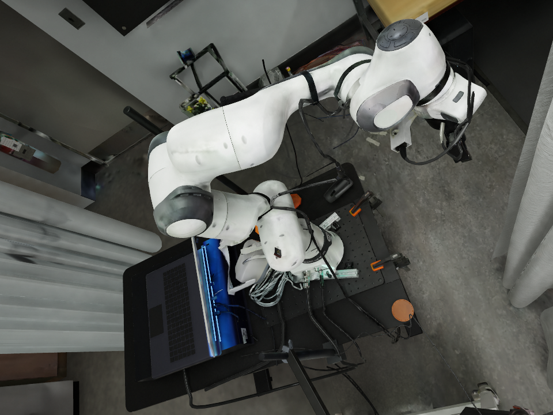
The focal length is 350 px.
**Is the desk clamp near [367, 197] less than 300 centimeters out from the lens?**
yes

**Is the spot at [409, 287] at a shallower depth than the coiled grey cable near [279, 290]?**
no

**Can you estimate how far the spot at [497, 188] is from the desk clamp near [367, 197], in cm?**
approximately 106 centimeters

